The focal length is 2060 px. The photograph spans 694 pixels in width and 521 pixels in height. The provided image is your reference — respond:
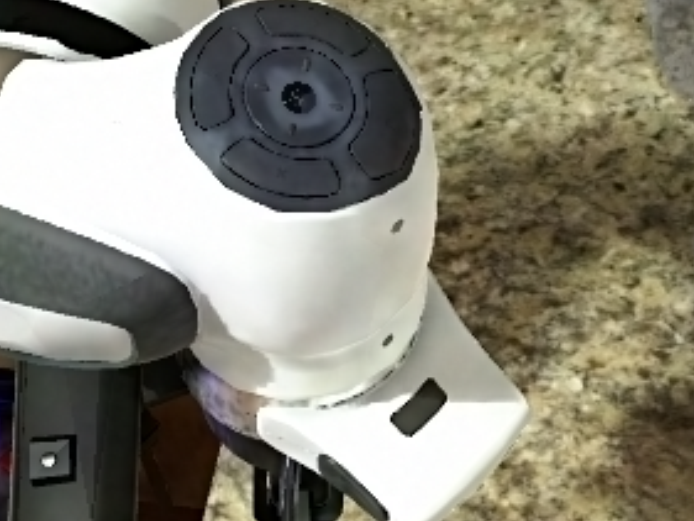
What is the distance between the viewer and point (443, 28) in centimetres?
133.7

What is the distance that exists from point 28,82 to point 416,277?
132mm

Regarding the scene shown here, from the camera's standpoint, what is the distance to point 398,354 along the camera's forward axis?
27.10 inches

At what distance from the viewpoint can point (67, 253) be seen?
23.86 inches

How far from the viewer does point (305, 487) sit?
2.583ft

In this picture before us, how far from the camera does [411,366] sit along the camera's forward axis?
2.297ft

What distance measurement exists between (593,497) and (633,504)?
0.073 ft

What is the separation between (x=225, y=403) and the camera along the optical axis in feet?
2.314

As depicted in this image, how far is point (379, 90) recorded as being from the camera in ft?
1.928

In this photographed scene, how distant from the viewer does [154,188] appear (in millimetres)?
587

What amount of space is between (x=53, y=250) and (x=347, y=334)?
9.4 centimetres

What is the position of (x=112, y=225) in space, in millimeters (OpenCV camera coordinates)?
(-68, -10, 601)

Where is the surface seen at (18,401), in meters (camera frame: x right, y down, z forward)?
(-0.116, 0.050, 0.739)

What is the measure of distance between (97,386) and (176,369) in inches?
1.12

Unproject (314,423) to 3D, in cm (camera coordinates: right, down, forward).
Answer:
(-1.1, 5.4, 69.0)

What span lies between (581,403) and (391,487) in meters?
0.503

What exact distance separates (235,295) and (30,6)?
10.6 centimetres

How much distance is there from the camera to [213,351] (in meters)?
0.674
